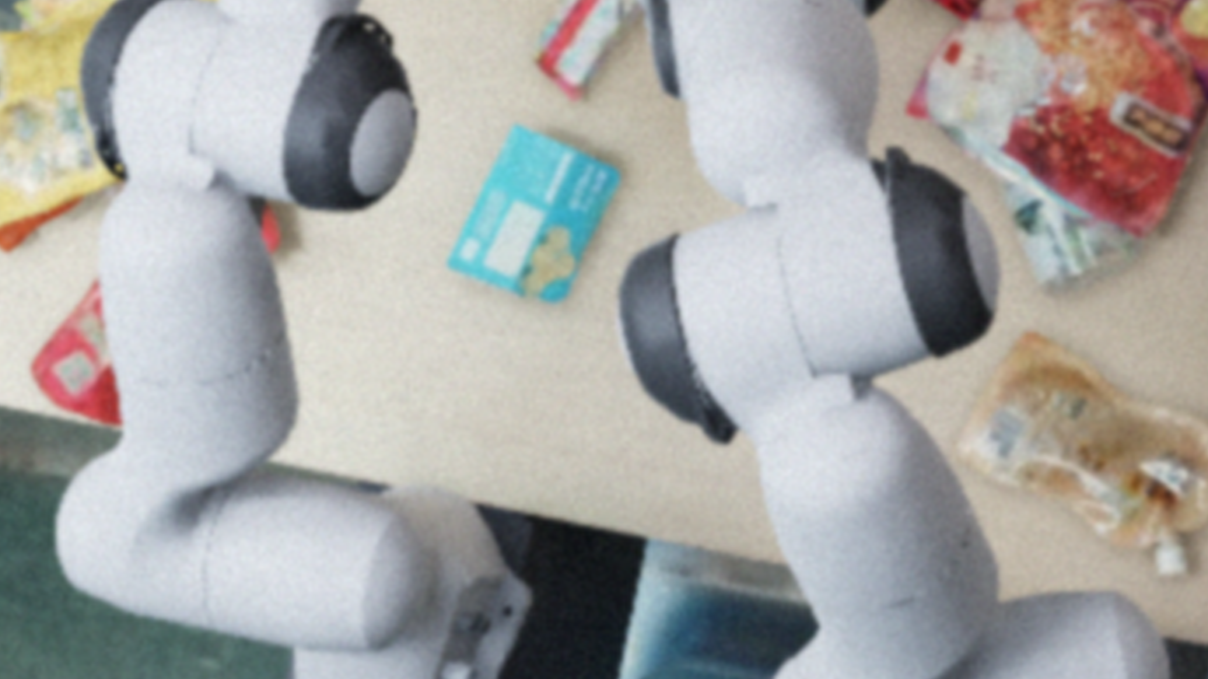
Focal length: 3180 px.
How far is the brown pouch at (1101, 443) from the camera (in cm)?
234.7
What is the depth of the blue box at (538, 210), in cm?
243.1
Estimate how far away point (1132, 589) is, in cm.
233.1
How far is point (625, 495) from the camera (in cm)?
242.8
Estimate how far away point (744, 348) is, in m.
1.766
